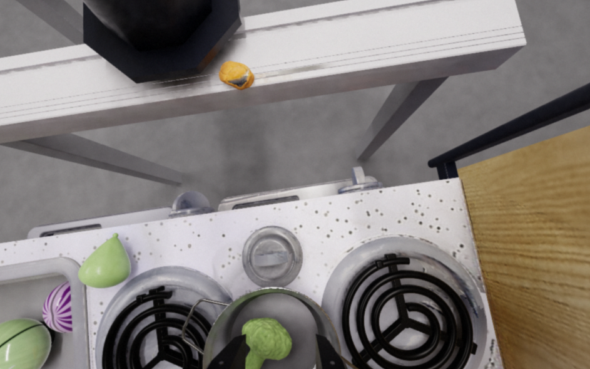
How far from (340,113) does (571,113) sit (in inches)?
25.87

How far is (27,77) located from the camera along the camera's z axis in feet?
0.88

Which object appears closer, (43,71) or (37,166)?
(43,71)

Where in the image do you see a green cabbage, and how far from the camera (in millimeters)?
[12, 354], 244 millimeters

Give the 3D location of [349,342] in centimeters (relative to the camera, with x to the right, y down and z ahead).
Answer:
(4.4, 12.6, 18.8)

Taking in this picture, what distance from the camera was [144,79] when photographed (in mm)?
229

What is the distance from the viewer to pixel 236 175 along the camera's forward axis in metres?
0.79

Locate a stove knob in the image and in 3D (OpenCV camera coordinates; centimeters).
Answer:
(273, 262), at (-1.8, 6.5, 19.8)

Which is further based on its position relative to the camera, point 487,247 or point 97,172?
point 97,172

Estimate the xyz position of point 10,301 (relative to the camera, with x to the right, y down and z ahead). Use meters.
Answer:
(-0.359, 0.148, 0.300)

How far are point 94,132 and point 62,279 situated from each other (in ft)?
2.45

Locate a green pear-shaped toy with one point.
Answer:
[99,274]

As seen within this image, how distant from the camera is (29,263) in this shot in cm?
22.7

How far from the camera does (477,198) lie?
0.20m

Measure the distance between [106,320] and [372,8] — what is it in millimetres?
395

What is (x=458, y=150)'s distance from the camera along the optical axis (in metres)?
0.27

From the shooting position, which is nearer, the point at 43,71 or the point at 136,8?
the point at 136,8

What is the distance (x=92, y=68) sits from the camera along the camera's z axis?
0.863ft

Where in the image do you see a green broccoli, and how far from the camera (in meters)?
(273, 337), 0.170 meters

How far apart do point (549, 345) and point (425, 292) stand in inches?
2.80

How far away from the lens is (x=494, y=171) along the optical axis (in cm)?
17.4
